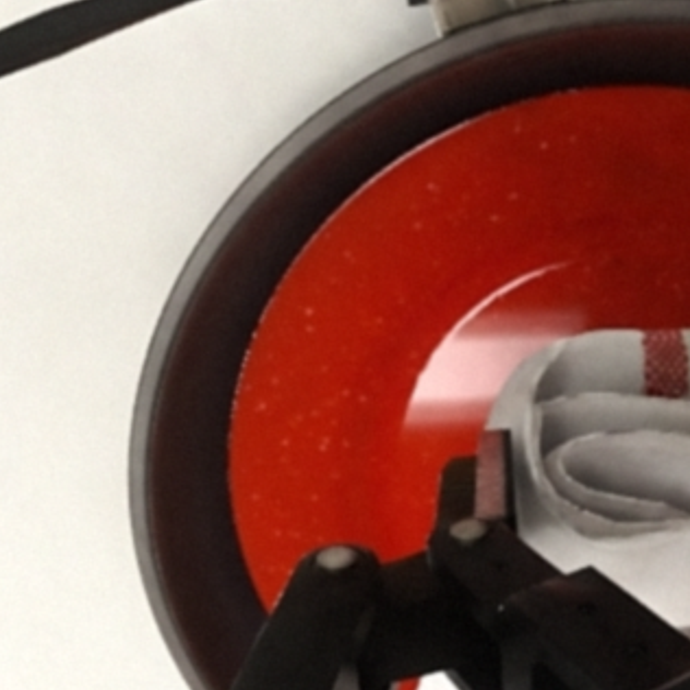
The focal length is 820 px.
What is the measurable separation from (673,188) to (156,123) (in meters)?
0.166

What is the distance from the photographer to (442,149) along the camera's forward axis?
0.723 feet

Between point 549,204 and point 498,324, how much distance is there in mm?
43

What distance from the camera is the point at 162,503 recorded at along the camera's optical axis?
24.2 centimetres

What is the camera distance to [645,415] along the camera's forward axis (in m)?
0.153

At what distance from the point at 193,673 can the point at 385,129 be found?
0.178 m

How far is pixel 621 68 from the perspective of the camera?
209 mm

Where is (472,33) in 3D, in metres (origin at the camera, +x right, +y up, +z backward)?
(0.028, 0.073, -0.182)

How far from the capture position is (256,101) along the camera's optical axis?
0.833 feet

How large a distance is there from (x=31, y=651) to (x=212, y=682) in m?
0.134

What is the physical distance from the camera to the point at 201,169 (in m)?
0.263

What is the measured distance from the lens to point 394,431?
0.267 meters

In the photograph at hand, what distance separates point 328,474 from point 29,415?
0.409 feet

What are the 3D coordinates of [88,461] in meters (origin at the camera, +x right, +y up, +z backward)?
(-0.099, -0.044, -0.303)

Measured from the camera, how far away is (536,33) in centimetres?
18.0

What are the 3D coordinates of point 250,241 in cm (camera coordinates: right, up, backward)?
(-2.6, 2.8, -22.1)

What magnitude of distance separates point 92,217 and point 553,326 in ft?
0.525

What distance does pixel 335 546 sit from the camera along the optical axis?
115 millimetres
